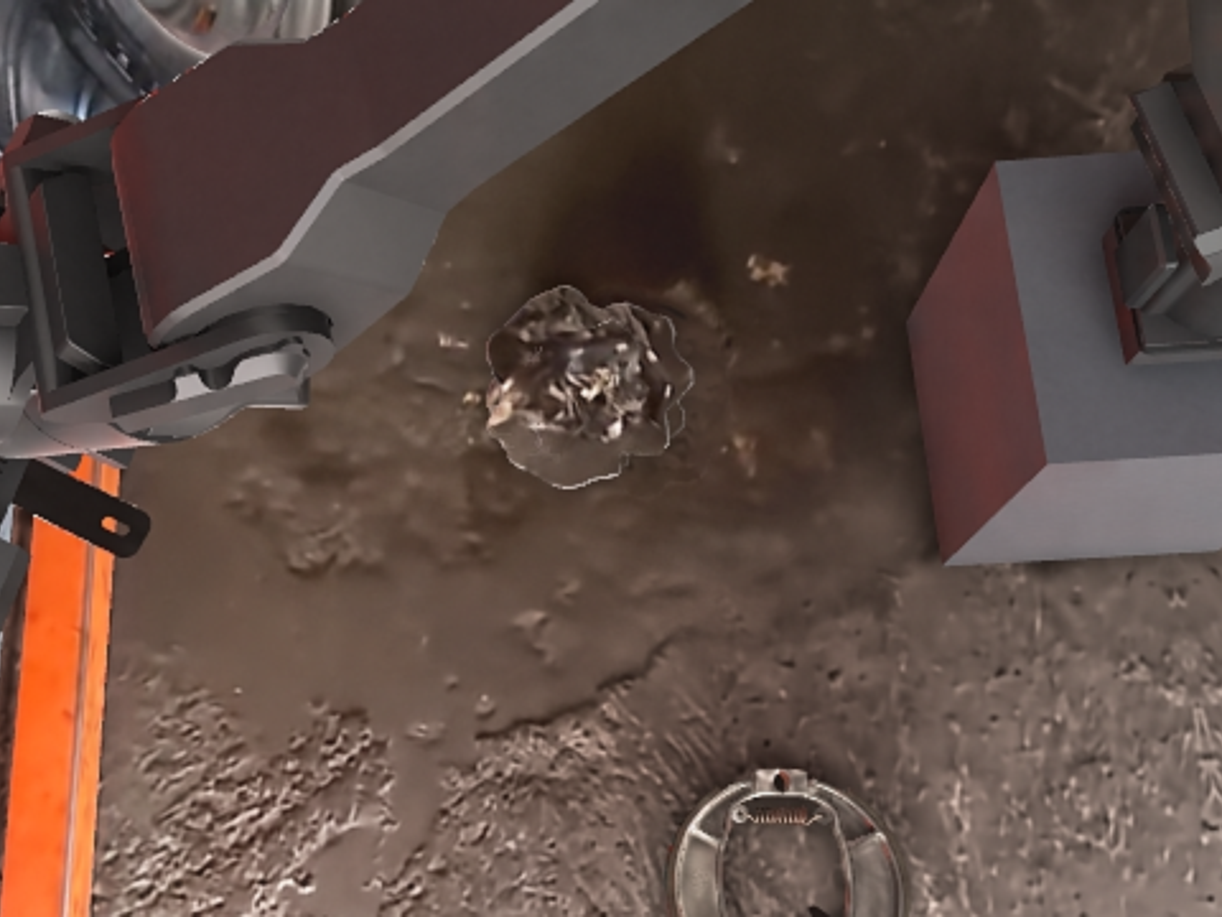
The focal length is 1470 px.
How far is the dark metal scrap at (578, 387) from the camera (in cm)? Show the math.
True span: about 11.1 cm
Edge pixels: (489, 387), (689, 387)
Span in the image = 689 - 489 = 200 px
Depth = focal length * true span / span in the image = 1470 * 11.1 / 200 = 81.6 cm
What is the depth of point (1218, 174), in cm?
47.3
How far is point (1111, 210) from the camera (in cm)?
63.5
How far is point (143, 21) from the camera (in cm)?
63.9
